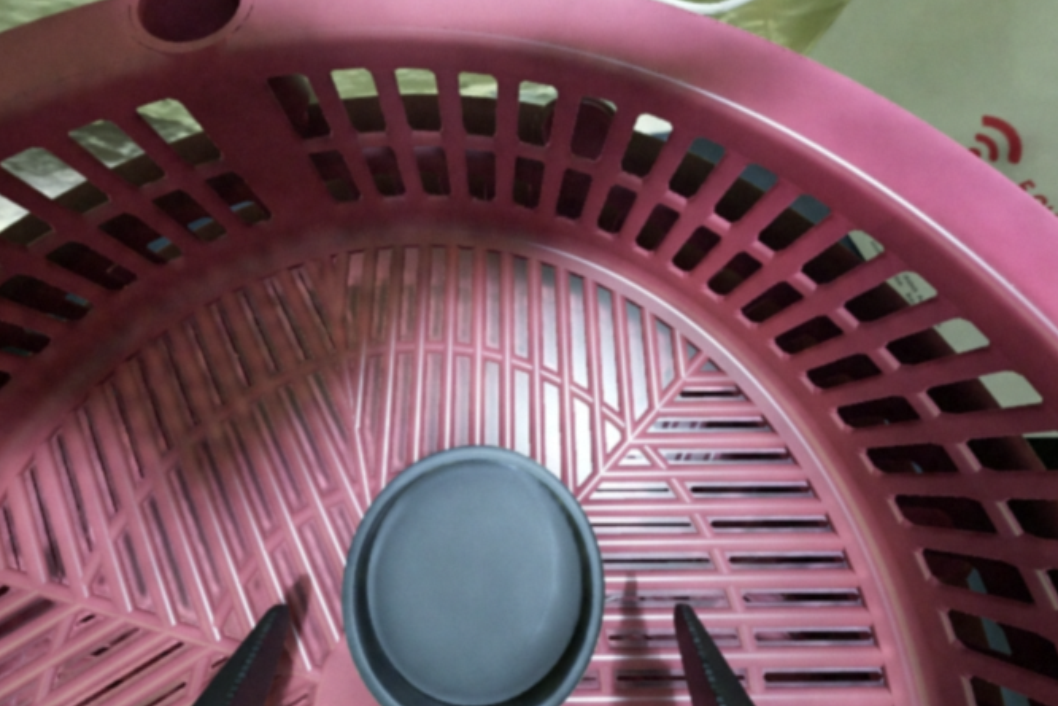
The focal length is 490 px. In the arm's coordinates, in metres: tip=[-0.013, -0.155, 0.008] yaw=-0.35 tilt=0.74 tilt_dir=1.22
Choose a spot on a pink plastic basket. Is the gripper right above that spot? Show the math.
Pink plastic basket: pixel (417, 304)
Where the gripper would land: (485, 578)
Offset right in the picture: about -0.021 m
Offset up in the picture: about 0.067 m
Picture right, in the arm's axes = (cos(yaw), sin(yaw)) = (cos(-0.35), sin(-0.35)) = (0.939, -0.343)
Picture up, in the arm's axes = (-sin(yaw), cos(yaw)) = (0.343, 0.939)
Move = offset right * picture right + offset up * picture up = -0.021 * (0.939, -0.343) + 0.067 * (0.343, 0.939) = (0.003, 0.070) m
Goal = tip + move = (-0.013, -0.155) + (0.003, 0.070) = (-0.010, -0.085) m
Length of the move = sqrt(0.003^2 + 0.070^2) = 0.070 m
Lined up (within 0.02 m)? 0.070 >= 0.02, so no
